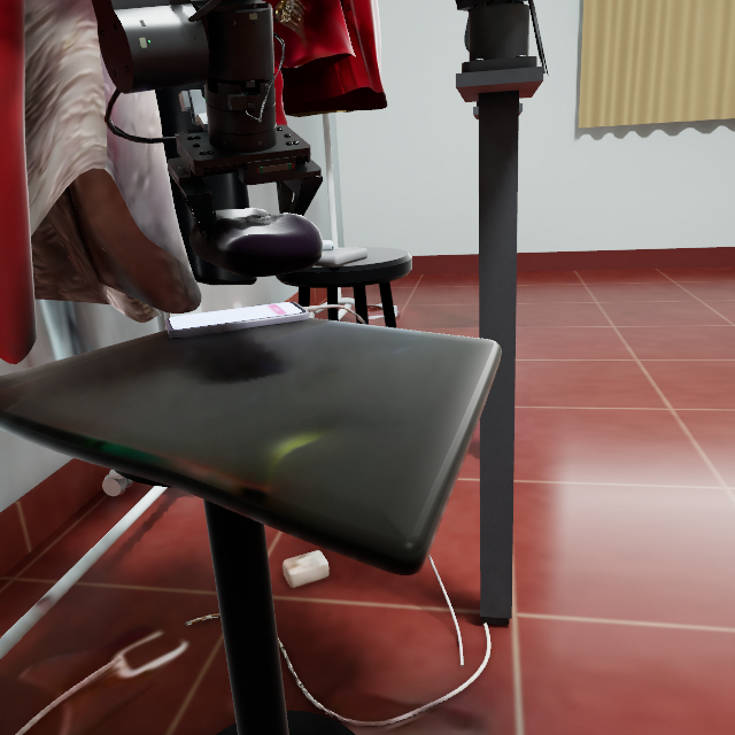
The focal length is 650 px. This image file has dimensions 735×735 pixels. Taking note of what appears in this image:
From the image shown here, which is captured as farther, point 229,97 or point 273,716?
point 273,716

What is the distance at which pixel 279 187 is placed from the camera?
0.620 meters

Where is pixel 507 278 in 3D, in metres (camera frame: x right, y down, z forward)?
(0.159, -0.101, 0.743)

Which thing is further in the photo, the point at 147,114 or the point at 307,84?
the point at 307,84

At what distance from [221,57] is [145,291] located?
445 mm

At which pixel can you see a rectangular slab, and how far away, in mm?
(349,257), 1093 mm

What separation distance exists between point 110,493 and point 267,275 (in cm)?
94.0

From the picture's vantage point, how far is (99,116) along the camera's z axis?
63.5cm

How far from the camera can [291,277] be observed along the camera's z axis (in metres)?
1.112

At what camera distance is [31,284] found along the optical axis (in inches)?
21.94

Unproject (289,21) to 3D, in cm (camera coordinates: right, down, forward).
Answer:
(-14.7, -65.6, 123.9)

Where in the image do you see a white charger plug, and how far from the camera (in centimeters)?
(298, 573), 99.3 centimeters

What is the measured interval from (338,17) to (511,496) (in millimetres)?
981

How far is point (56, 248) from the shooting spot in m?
1.068

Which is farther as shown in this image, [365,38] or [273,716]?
[365,38]

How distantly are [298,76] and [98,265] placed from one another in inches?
28.30

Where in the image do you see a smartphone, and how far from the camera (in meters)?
(231,320), 0.750 meters

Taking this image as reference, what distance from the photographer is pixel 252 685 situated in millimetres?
585

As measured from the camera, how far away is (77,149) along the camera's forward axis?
0.629 metres

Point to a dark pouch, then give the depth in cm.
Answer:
[295, 246], 53.1 cm

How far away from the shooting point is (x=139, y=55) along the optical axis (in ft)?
1.459
